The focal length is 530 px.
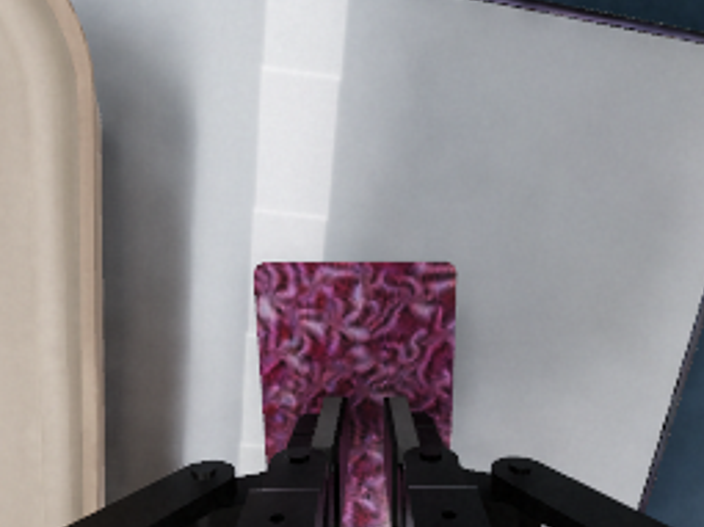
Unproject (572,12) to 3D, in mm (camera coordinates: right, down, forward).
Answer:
(58, -61, 143)

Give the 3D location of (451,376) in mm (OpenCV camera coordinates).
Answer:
(31, 35, 152)

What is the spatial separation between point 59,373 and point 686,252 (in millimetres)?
162

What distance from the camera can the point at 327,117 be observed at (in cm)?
15.0

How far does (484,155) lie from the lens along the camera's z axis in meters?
0.148

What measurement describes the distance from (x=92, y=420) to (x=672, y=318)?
0.513 feet

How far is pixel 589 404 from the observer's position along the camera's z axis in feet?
0.501

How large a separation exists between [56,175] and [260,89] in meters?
0.060

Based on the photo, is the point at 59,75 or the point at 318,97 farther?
the point at 318,97

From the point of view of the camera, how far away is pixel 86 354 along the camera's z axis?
4.55 inches

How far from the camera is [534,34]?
0.145 metres

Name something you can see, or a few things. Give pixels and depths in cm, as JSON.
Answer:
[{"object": "beige lidded food box", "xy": [81, 53], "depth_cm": 11.0}]

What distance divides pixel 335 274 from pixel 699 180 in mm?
105

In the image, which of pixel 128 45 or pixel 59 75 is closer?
pixel 59 75

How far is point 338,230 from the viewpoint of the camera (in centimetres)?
15.2

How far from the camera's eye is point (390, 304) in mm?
152

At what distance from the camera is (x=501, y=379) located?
154mm
